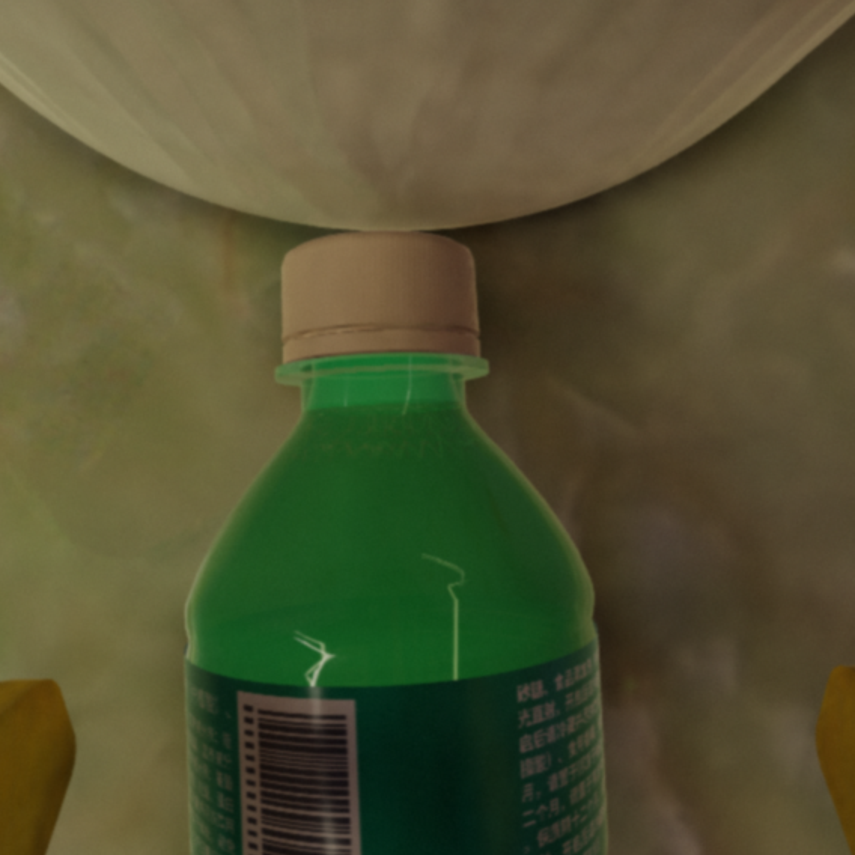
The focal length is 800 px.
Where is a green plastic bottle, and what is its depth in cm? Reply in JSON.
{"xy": [366, 569], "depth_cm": 9.6}
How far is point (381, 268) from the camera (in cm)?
11.0
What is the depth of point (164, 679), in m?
0.152
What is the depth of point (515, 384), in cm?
15.7
